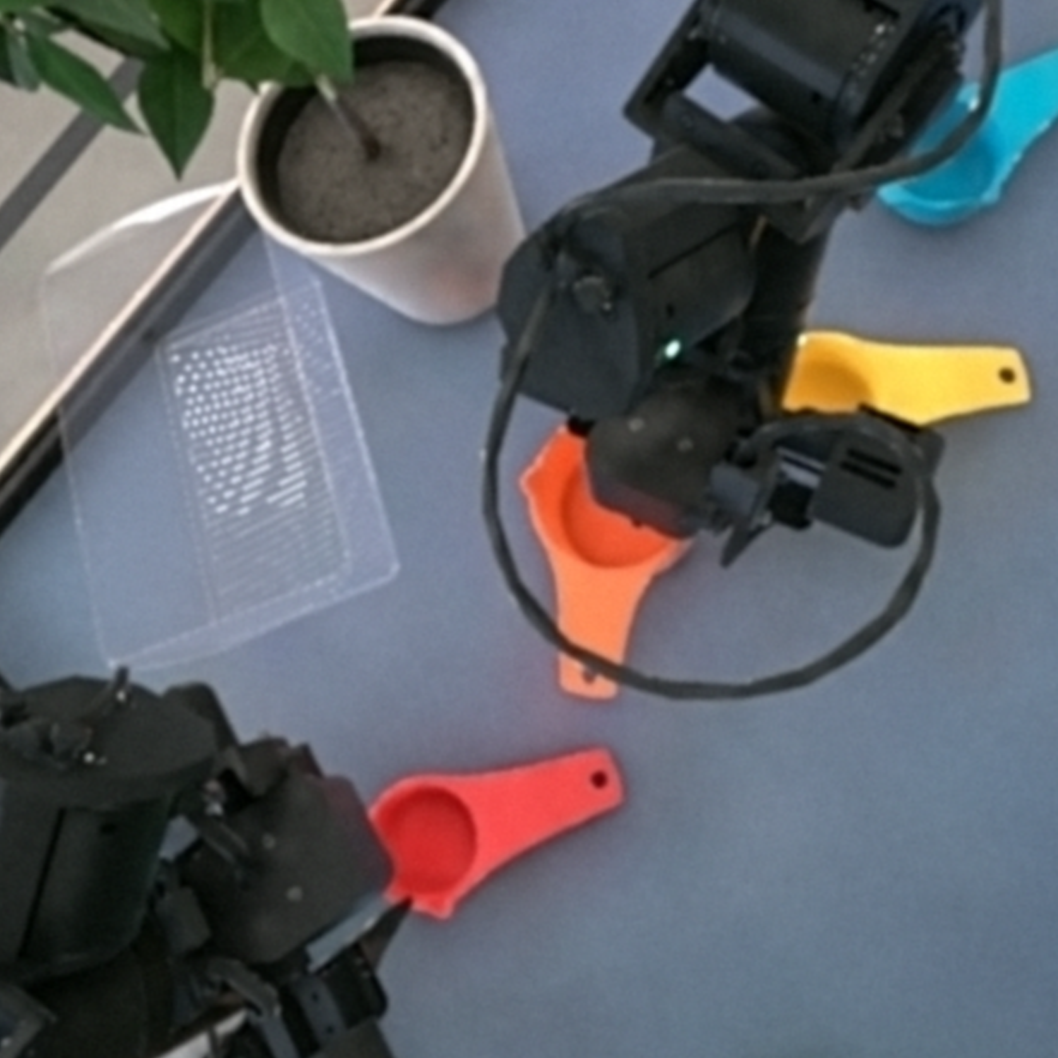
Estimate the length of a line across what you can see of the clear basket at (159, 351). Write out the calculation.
True span ≈ 15.4 cm
Edge pixels: (67, 459), (347, 380)
Apparent span = √((347 - 67)² + (459 - 380)²) = 291 px
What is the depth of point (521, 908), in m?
0.520
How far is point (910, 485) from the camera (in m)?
0.393
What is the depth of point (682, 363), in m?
0.392
